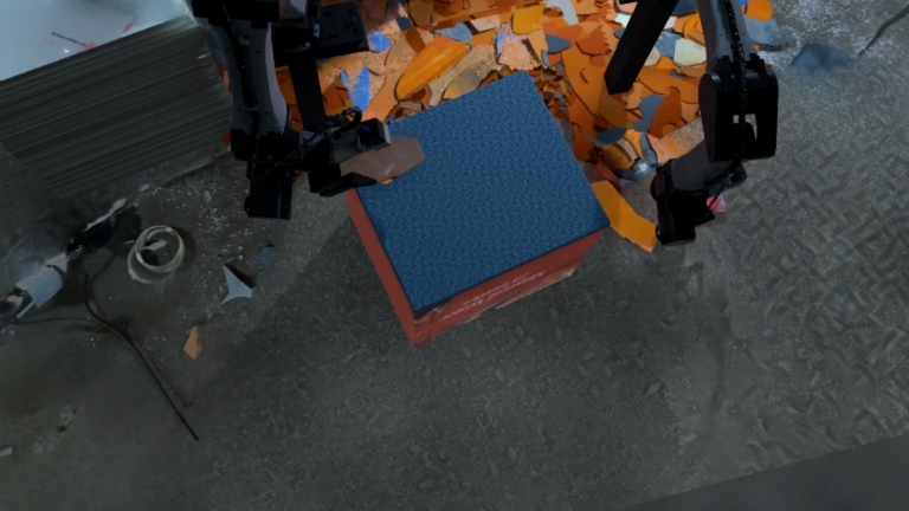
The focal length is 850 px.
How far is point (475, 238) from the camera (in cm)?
132.8
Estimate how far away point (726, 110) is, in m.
1.179
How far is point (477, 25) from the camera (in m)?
1.754
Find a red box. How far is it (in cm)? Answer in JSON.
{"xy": [439, 276], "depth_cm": 130.7}
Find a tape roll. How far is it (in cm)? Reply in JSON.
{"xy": [166, 230], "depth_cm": 160.7}
